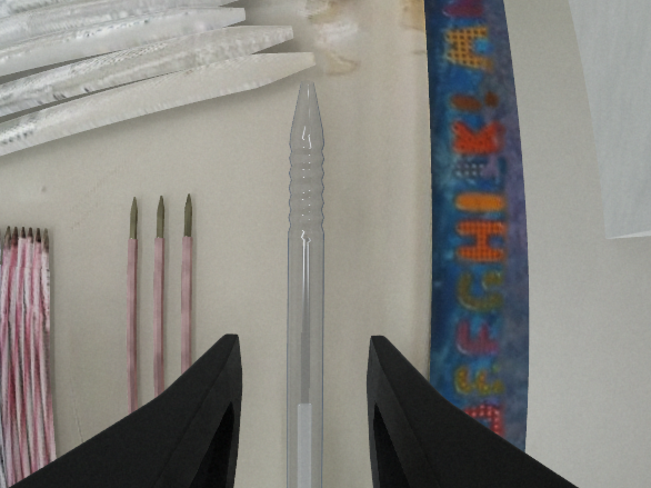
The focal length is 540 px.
Operator: Calculate the distance from the pen barrel at 86,109 to point 231,415. Use metres. Round it. Number only.
Robot: 0.09
Operator: From where this photo was taken, how far away is the pen barrel at 86,109, in metres? Round it. Number only.
Robot: 0.14
Operator: Give the depth of the pink stick at 159,309 relative to the camera. Use metres. Round it. Number only.
Robot: 0.14
Operator: What's the length of the vector from the clear tube at 306,300 to point 398,87, in metres? Round it. Number only.
Robot: 0.06
Operator: For the clear tube at 306,300 and point 231,415, whose distance to the camera is larger?
Robot: clear tube at 306,300
